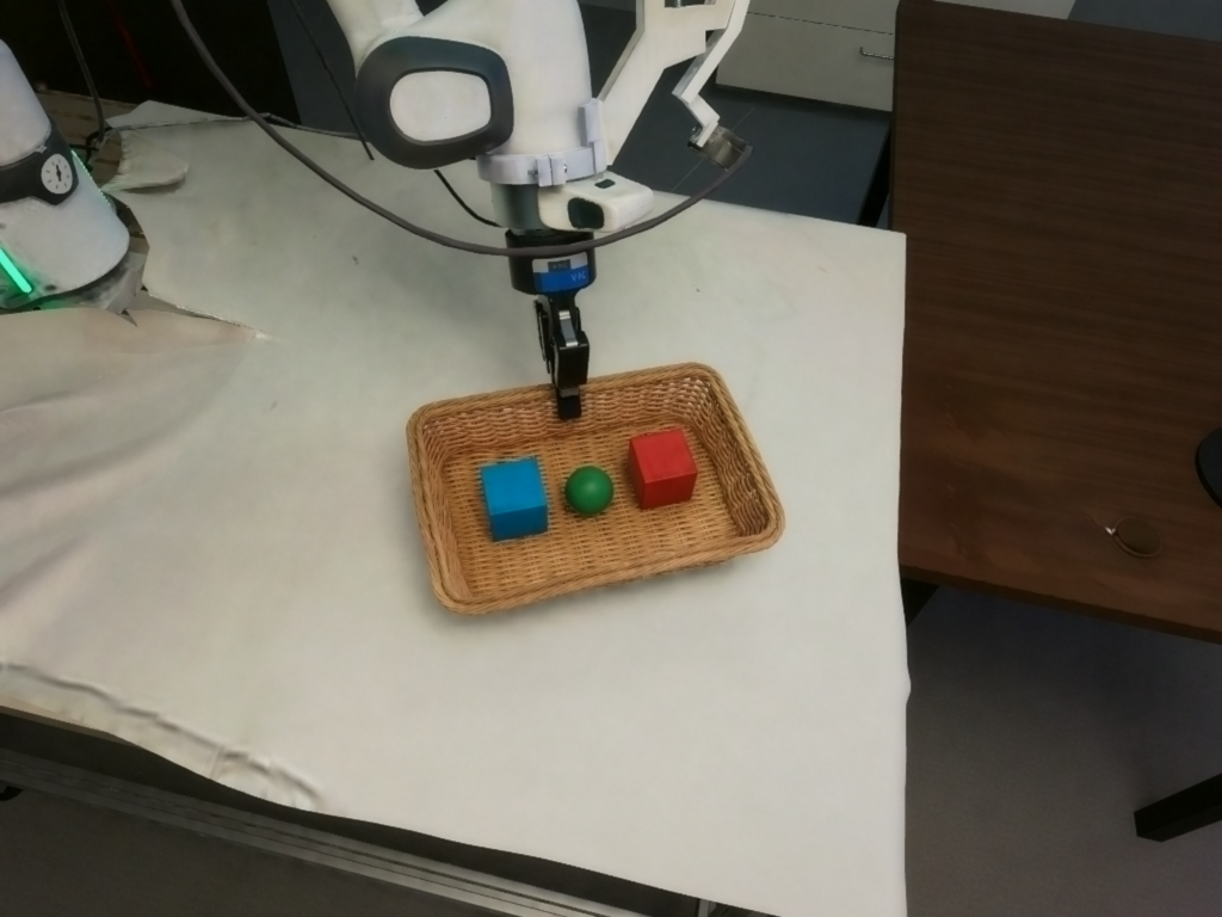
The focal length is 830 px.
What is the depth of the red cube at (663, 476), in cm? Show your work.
Actual size: about 6.8 cm
Edges: (655, 433), (669, 504)
Apparent size = sqrt((669 - 655)^2 + (504 - 433)^2) = 72 px
Distance from the camera = focal length * actual size / apparent size = 830 * 6.8 / 72 = 78.4 cm
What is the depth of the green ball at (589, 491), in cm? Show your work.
Actual size: about 4.4 cm
Edges: (571, 473), (606, 508)
Apparent size = sqrt((606 - 571)^2 + (508 - 473)^2) = 49 px
Distance from the camera = focal length * actual size / apparent size = 830 * 4.4 / 49 = 74.5 cm
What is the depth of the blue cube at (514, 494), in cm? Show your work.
Actual size: about 6.8 cm
Edges: (508, 462), (522, 536)
Apparent size = sqrt((522 - 508)^2 + (536 - 462)^2) = 75 px
Distance from the camera = focal length * actual size / apparent size = 830 * 6.8 / 75 = 75.3 cm
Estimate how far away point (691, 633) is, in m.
0.717
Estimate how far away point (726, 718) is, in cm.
67.4
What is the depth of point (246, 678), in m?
0.676
